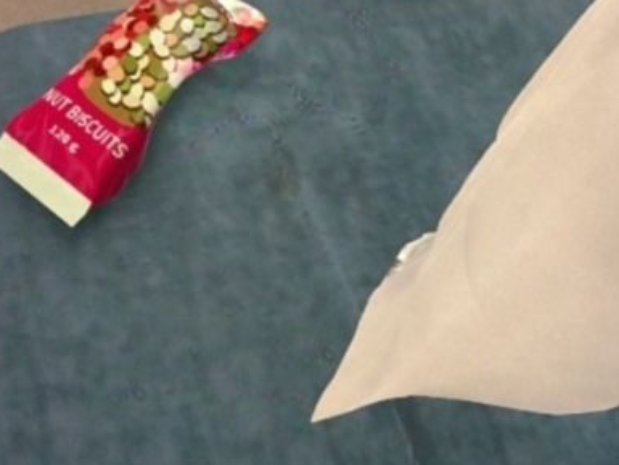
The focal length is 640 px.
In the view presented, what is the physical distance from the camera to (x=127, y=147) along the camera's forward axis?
364 millimetres

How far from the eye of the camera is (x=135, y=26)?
0.37m

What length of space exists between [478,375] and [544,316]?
17 mm

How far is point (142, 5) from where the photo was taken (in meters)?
0.38

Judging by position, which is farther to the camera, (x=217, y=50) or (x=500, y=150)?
(x=217, y=50)

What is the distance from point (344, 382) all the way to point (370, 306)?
3.6 cm

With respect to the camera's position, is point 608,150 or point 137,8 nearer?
point 608,150

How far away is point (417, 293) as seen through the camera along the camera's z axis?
0.11 m

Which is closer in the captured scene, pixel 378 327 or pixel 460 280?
pixel 460 280

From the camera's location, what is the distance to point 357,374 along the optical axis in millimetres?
128

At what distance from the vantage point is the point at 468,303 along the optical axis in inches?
3.69

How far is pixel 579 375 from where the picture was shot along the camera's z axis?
0.289ft

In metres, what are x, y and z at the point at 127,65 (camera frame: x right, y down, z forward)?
(-0.099, -0.092, 0.365)

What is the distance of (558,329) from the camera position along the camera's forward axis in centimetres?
8.5

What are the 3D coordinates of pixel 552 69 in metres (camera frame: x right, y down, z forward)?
(0.044, -0.030, 0.112)
